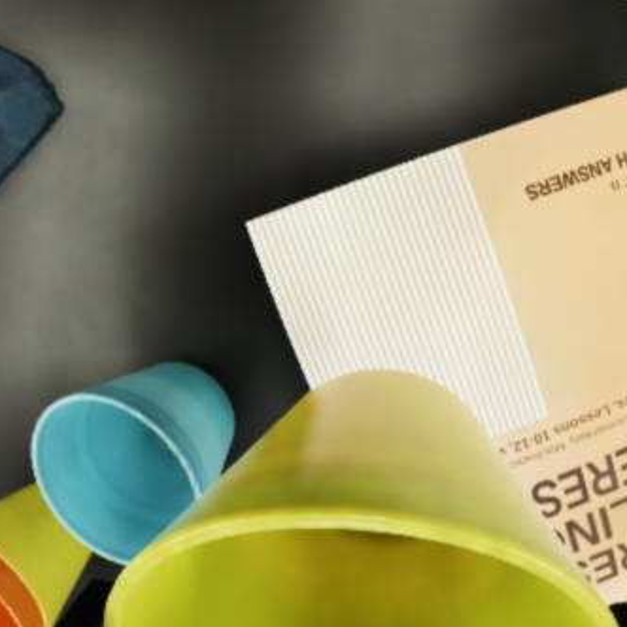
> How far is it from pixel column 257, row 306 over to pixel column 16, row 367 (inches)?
Approximately 6.4 inches.
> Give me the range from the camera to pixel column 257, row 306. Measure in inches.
Somewhere near 10.3 inches.
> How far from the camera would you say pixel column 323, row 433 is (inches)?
Approximately 3.4 inches.
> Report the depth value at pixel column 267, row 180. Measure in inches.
The camera is 9.8 inches from pixel column 267, row 180.
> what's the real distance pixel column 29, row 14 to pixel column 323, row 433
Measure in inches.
About 11.9 inches.
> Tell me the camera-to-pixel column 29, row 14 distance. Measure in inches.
Pixel column 29, row 14 sits about 9.9 inches away.
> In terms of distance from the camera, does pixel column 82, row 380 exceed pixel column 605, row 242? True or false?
True
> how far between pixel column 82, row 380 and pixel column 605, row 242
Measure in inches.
approx 10.7 inches
